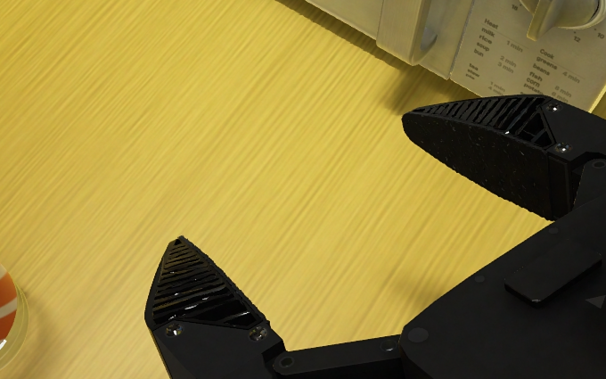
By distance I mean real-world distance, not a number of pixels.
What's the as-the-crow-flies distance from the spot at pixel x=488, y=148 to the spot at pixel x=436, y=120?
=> 2.5 centimetres
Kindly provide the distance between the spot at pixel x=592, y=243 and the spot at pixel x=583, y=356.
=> 3.6 centimetres
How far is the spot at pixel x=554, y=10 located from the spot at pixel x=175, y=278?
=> 23.5 centimetres
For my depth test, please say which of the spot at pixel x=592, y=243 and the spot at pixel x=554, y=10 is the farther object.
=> the spot at pixel x=554, y=10
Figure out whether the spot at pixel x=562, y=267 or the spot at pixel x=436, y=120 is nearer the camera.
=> the spot at pixel x=562, y=267
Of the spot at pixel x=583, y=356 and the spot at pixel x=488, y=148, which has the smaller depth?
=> the spot at pixel x=583, y=356
